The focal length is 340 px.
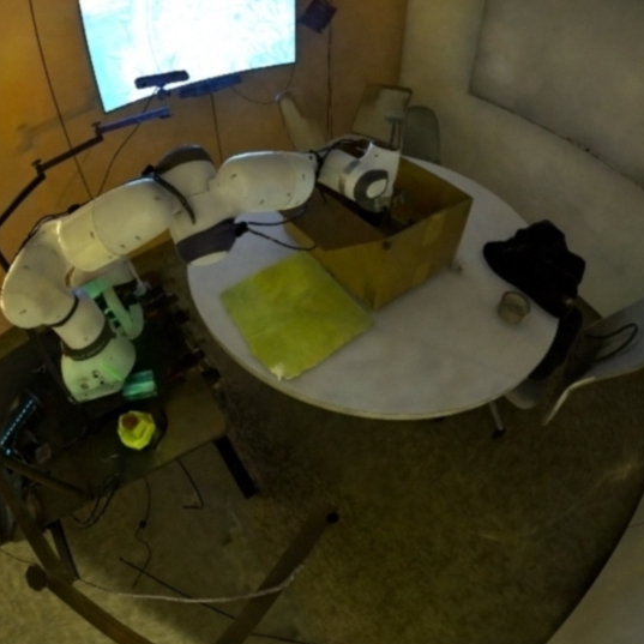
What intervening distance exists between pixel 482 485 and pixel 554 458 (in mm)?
447

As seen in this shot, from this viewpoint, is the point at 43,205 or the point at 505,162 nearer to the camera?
the point at 43,205

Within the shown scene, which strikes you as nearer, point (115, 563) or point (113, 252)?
point (113, 252)

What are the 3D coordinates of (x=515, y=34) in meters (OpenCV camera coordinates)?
(1.212, -1.828, 1.351)

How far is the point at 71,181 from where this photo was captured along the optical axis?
1.513 meters

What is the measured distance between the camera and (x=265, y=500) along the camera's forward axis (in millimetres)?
1258

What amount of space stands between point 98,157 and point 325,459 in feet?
6.726

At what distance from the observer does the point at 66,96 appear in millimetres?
1162

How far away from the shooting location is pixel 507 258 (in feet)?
3.377

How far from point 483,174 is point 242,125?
179.0 centimetres

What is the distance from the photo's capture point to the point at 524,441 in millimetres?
1390

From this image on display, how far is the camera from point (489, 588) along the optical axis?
38.89 inches

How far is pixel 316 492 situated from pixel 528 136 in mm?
2456

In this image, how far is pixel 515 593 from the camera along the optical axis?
95.5 cm

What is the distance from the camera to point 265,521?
47.44 inches

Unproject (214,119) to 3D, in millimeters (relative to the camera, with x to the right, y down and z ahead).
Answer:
(-686, -1286, 1821)

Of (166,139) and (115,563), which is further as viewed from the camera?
(166,139)

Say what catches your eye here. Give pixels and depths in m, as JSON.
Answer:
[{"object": "chair", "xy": [413, 122], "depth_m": 1.631}, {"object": "stop button", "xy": [136, 437], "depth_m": 0.621}, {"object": "yellow-green towel", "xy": [299, 307], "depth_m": 0.939}, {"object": "black cloth", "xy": [555, 282], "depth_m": 0.915}]
